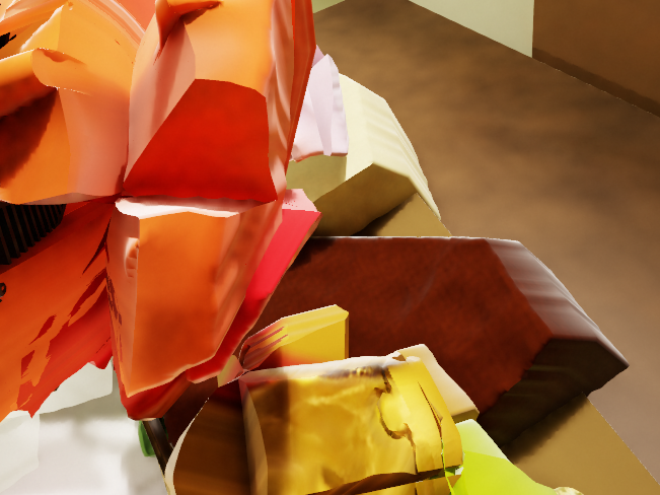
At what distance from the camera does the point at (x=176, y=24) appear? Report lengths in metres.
0.142 m
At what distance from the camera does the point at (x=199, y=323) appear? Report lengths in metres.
0.131 m
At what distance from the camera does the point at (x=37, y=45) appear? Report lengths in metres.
0.130 m
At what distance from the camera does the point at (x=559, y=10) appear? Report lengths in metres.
0.796 m
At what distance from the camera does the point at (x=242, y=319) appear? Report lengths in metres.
0.160 m
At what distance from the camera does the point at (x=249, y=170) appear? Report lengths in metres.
0.166 m
